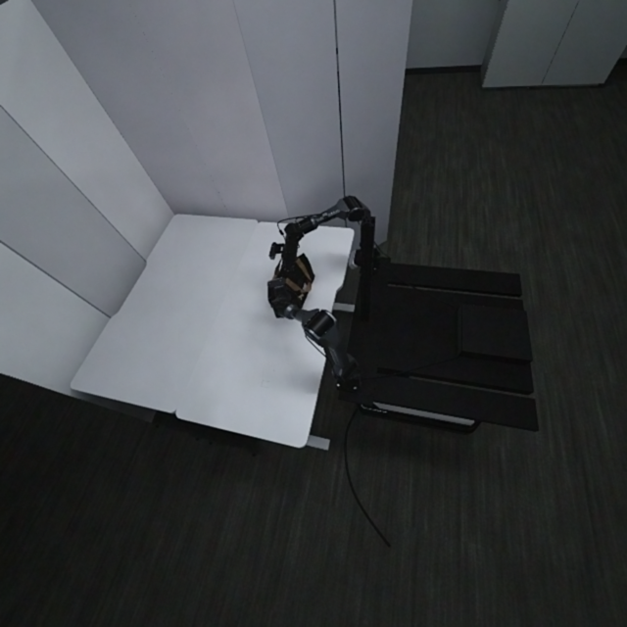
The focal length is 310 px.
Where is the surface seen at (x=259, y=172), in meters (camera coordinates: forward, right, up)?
(1.621, -0.287, 0.743)

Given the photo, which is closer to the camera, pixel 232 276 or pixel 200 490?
pixel 232 276

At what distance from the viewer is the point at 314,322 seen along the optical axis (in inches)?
37.82

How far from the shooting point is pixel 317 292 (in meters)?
1.569

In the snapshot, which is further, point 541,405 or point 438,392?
point 541,405

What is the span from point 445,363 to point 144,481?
6.335ft

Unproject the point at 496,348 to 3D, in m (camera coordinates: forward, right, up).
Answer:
(1.240, 0.739, -0.141)

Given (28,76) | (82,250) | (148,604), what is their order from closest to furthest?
1. (28,76)
2. (82,250)
3. (148,604)

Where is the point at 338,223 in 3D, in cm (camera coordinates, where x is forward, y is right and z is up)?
(214.2, 17.5, 62.6)

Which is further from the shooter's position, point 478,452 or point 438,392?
point 478,452

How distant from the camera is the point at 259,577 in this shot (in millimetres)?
1616

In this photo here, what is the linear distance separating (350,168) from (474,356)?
1.272m

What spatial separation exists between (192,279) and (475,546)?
80.67 inches

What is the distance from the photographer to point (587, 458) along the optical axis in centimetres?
169.1

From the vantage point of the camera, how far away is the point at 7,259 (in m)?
1.201

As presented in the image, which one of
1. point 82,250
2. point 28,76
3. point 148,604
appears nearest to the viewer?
point 28,76

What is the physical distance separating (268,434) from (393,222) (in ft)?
7.122

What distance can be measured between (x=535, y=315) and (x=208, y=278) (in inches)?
86.06

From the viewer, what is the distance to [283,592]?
5.163 ft

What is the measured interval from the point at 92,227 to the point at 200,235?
547 millimetres

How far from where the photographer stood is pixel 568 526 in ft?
5.110

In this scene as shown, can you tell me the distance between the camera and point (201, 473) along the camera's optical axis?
6.255 feet

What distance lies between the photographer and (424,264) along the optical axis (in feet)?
8.117
